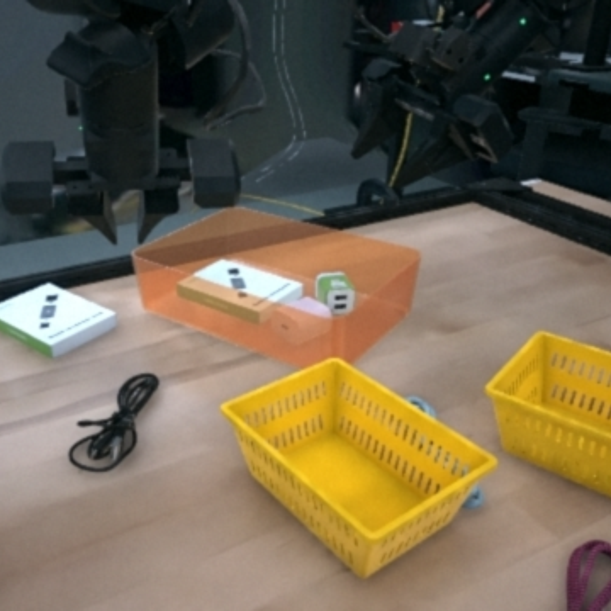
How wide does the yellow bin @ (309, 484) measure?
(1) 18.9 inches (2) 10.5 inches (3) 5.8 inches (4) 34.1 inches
3
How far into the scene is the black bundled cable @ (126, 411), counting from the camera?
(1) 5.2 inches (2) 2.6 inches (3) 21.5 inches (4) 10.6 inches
3
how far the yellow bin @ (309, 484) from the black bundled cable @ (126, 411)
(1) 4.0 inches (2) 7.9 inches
2
